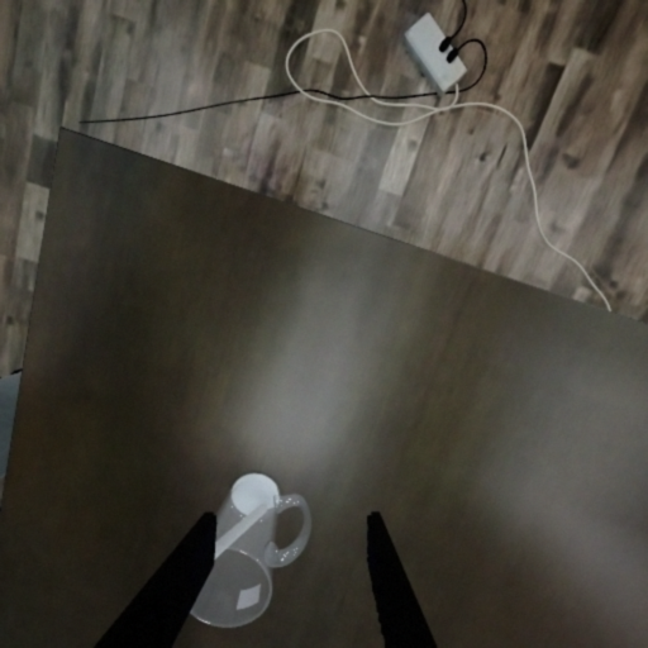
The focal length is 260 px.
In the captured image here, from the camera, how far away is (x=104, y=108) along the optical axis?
970 millimetres

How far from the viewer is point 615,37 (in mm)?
926

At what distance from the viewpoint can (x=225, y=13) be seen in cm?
92.4

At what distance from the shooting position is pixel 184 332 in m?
0.296

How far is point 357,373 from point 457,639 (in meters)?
0.409

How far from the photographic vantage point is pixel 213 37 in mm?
935

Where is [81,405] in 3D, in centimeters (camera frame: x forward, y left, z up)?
(31.0, 29.4, -9.9)

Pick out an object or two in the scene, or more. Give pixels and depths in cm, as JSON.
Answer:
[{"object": "white power strip", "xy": [429, 36], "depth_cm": 90.1}, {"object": "clear cup", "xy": [228, 587], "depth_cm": 25.3}]

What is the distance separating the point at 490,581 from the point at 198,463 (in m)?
0.416

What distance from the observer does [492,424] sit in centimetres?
30.9

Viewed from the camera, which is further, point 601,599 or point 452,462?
point 601,599

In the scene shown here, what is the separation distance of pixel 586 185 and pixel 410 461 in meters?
1.345

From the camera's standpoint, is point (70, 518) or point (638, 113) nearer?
point (70, 518)

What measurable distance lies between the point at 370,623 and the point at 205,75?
1552mm

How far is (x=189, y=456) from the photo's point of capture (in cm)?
31.8

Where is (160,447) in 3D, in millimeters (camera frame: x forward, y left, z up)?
(317, 203, -153)

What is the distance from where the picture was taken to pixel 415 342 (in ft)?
0.971

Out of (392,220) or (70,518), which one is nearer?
(70,518)
